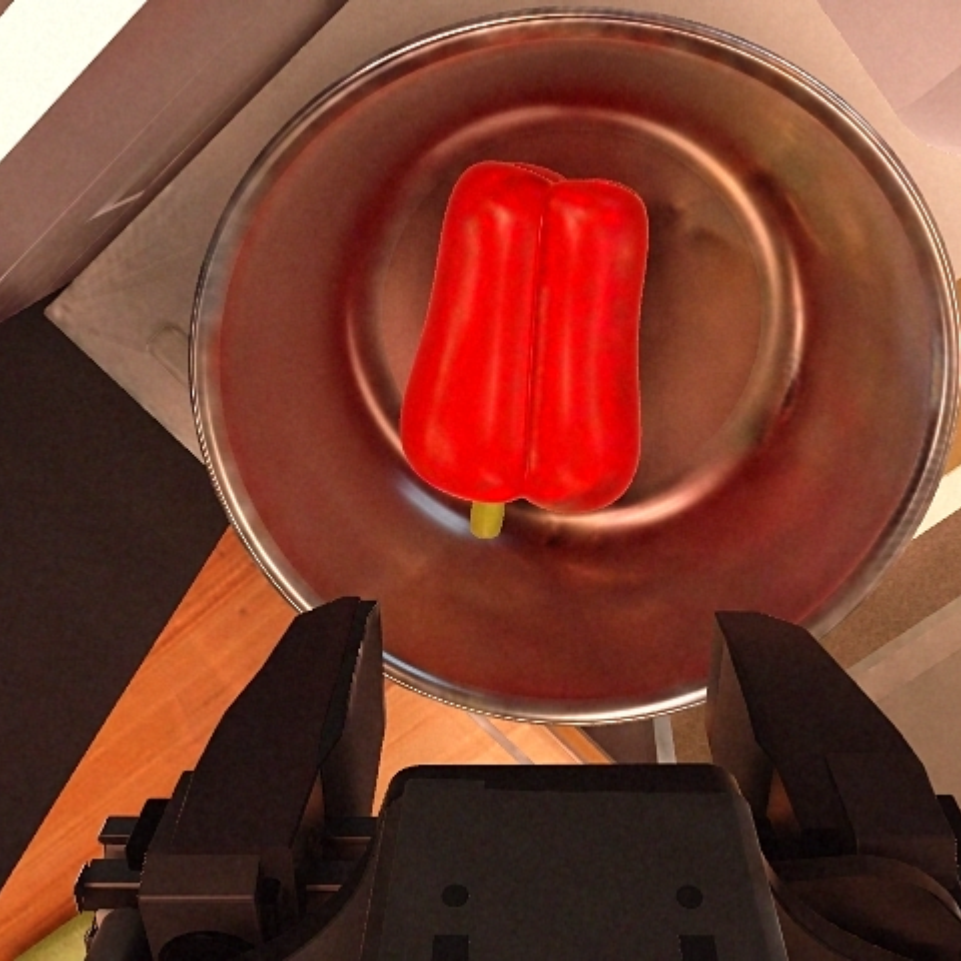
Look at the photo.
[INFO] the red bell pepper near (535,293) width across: 0.037 m
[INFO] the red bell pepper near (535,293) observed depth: 0.171 m
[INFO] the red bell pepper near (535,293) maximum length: 0.054 m
